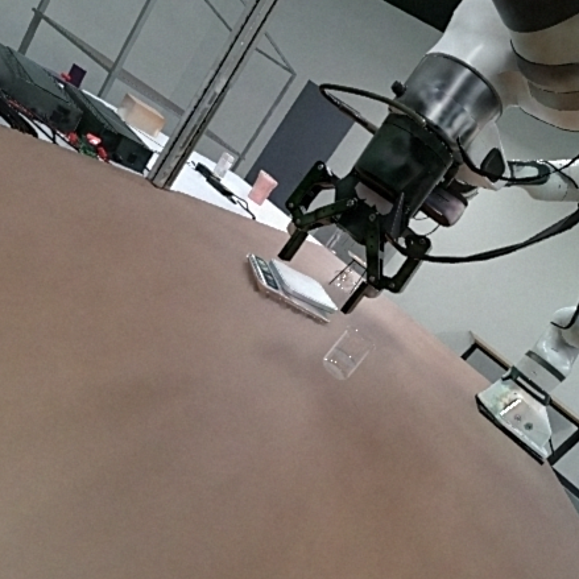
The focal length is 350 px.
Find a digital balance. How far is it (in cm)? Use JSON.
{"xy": [269, 274], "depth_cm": 72.2}
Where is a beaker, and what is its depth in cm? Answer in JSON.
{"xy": [354, 354], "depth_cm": 54.2}
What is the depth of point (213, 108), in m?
0.776
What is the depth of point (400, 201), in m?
0.295
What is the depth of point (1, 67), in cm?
66.2
